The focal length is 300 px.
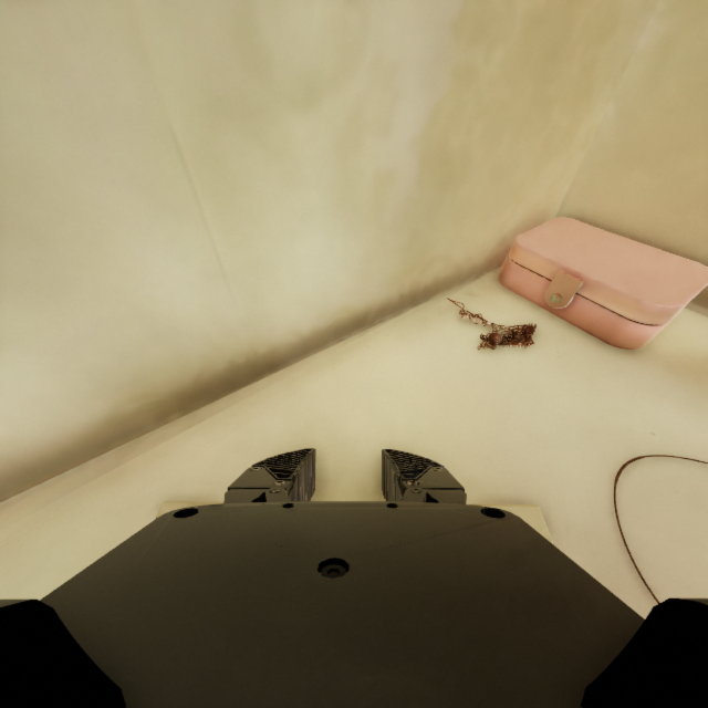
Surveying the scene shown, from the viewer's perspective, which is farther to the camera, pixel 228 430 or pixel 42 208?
pixel 228 430

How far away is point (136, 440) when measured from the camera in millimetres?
217

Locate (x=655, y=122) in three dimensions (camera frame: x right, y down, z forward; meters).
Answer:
(0.290, -0.223, 0.285)

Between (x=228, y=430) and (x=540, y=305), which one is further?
(x=540, y=305)

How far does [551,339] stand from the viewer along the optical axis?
290 millimetres

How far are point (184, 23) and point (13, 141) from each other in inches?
3.02

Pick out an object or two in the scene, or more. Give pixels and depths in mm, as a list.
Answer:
- pink jewelry box (572, 278): 282 mm

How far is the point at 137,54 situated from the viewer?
11.2 centimetres

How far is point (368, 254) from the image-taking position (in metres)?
0.240

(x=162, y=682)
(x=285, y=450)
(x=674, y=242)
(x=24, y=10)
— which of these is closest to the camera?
(x=162, y=682)

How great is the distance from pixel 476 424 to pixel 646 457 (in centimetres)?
11.5

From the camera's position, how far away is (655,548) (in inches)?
6.71

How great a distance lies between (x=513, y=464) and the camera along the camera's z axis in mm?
204

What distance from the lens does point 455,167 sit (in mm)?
236

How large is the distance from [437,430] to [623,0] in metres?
0.366

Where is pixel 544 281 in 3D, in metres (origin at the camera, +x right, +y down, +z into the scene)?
(0.199, -0.076, 0.308)

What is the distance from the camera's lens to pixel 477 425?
22.5cm

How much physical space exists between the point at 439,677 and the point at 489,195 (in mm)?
335
